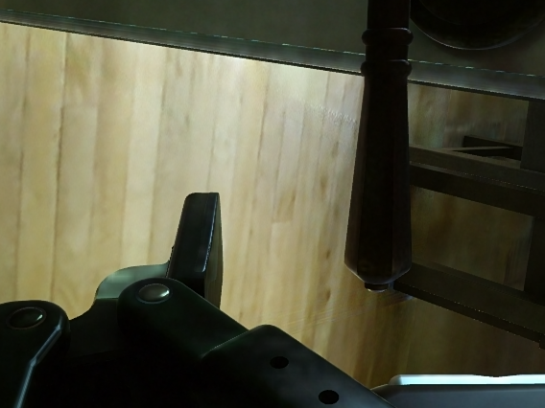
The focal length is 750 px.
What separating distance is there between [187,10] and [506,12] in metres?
0.169

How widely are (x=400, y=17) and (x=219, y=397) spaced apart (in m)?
0.144

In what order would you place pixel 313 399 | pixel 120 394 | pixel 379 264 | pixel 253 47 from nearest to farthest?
pixel 313 399, pixel 120 394, pixel 379 264, pixel 253 47

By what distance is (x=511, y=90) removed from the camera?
0.843 feet

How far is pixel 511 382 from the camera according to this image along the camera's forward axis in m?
0.104

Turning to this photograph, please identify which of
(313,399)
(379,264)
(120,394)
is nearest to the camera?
(313,399)

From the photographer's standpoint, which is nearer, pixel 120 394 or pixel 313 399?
pixel 313 399

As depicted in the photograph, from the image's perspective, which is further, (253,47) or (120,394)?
(253,47)

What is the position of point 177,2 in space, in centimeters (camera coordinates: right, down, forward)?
(-4.6, -9.8, 36.3)

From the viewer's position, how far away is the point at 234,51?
1.144 feet

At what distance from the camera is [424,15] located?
0.262 metres

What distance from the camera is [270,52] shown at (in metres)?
0.331

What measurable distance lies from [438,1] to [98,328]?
0.601 ft

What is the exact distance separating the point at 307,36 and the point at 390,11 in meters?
0.102

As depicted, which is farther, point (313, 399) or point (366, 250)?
point (366, 250)

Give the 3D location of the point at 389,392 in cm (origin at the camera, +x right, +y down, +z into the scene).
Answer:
(1.6, 2.5, 10.1)

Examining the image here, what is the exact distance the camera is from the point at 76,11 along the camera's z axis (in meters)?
0.425

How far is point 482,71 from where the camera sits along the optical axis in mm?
260

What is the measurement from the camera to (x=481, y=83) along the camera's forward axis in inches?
10.38

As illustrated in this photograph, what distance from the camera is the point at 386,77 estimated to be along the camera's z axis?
0.701 feet

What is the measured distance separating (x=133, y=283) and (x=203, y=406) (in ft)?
0.087

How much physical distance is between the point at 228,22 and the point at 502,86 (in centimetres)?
13.6

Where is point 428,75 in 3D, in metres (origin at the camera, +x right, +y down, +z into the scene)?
(0.058, -0.048, 0.277)
